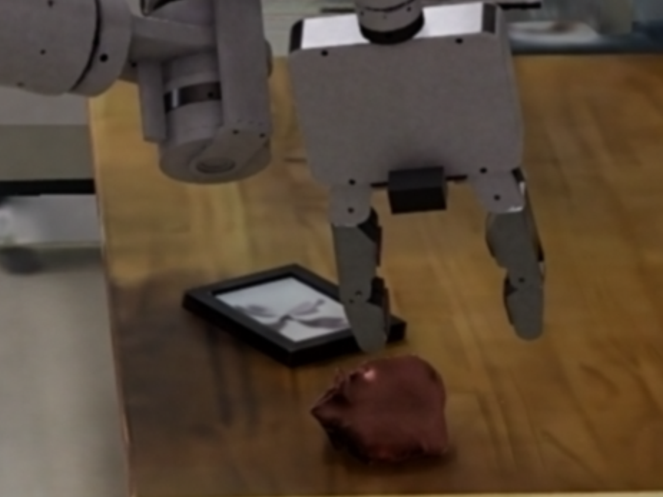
> distance camera the spot at (308, 358)
(A) 3.47 m (B) 7.35 m
A
> How far into the scene is the spot at (536, 327), counting from the camera?
(A) 3.22 m (B) 1.53 m
A
> What's the range from the camera to the spot at (473, 338)?
(A) 8.94 m (B) 2.22 m (C) 3.53 m (D) 5.62 m
C
> From where this photo was taken, how far away is the spot at (567, 365)?
(A) 7.12 m (B) 3.48 m
B
> How far does the camera sit from the spot at (454, 145)?
(A) 1.80 m (B) 1.04 m (C) 3.10 m (D) 0.60 m
C
> Let me know the depth of the spot at (105, 10).
(A) 0.76 m (B) 6.35 m (C) 3.13 m (D) 1.55 m
C
> How far into the scene is the spot at (404, 88), counting from the camera?
(A) 6.37 m (B) 3.07 m
B
